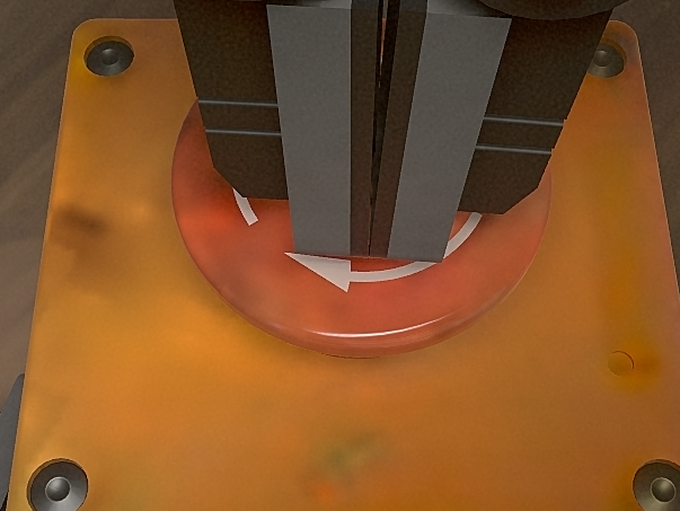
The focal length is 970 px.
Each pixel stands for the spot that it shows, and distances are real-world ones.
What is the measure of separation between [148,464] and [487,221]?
1.75 inches

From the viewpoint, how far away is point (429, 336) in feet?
0.297

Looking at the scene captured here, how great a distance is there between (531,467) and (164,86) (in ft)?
0.215

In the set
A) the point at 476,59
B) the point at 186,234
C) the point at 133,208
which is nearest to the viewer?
the point at 476,59

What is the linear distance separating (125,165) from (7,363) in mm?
73

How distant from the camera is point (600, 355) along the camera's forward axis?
11.0 centimetres

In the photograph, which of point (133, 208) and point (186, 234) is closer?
point (186, 234)

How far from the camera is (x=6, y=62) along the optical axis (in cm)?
20.5

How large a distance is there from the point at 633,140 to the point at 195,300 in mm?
58

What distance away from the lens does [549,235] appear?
117 mm

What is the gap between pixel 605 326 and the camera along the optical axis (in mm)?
112

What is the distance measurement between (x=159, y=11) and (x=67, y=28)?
0.020 m

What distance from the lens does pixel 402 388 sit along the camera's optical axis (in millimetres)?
108

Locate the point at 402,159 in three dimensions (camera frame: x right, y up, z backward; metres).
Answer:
(0.005, 0.007, -0.072)

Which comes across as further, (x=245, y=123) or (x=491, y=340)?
(x=491, y=340)

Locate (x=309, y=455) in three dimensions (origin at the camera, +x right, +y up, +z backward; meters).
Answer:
(-0.003, -0.022, -0.105)

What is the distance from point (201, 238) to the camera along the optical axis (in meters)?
0.094

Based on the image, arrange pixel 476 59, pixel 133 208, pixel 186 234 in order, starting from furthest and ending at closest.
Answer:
pixel 133 208, pixel 186 234, pixel 476 59

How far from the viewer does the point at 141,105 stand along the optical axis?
0.407ft

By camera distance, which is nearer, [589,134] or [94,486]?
[94,486]

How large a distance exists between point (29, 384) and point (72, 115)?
36 mm

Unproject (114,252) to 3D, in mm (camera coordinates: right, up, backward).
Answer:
(-27, 0, -115)

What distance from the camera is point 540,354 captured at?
0.361ft
